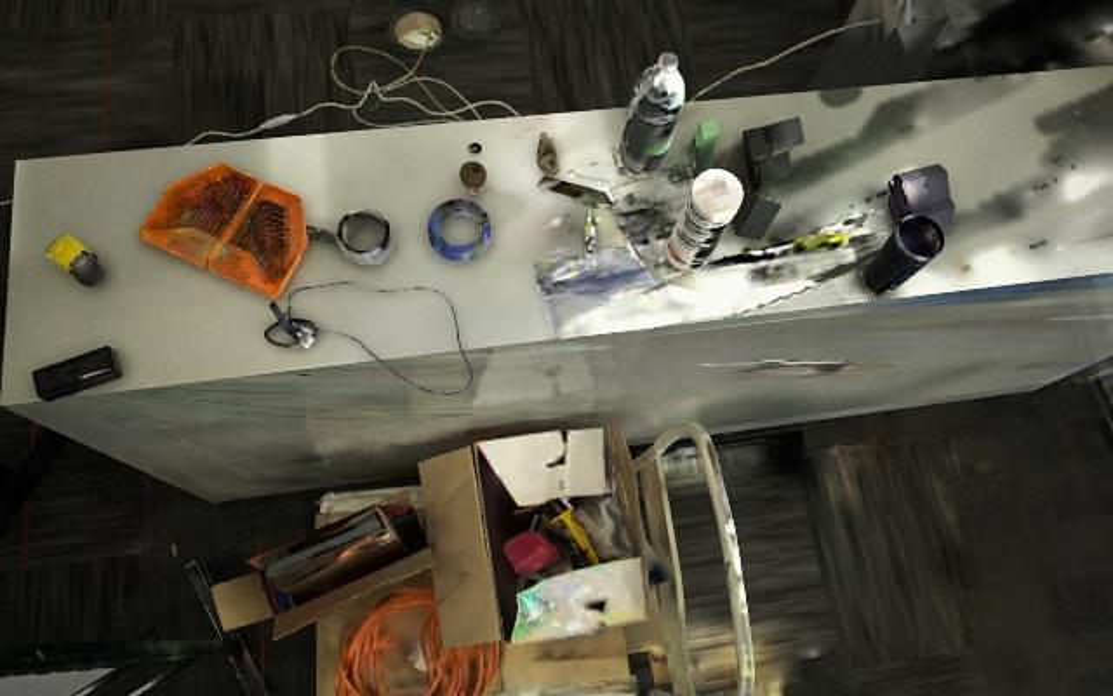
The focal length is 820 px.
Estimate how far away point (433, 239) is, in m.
1.444
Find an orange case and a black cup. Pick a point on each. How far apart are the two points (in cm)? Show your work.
Orange case: at (211, 235), depth: about 142.3 cm
Black cup: at (903, 251), depth: about 136.5 cm
Gap across the image: about 118.0 cm
Depth gap = 142.3 - 136.5 = 5.8 cm
Straight-line distance = sqrt(gap across the image^2 + depth gap^2) = sqrt(118.0^2 + 5.8^2) = 118.1 cm
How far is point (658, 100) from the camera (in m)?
1.361
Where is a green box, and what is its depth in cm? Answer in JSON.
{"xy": [705, 157], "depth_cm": 152.9}
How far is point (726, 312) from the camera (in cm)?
146.6
